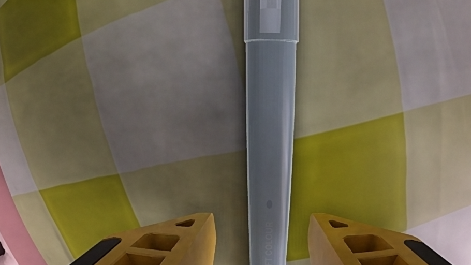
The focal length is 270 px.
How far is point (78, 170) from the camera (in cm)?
9.9
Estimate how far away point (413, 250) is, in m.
0.06
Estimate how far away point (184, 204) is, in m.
0.10
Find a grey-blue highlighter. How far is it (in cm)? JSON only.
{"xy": [268, 253], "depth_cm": 9.5}
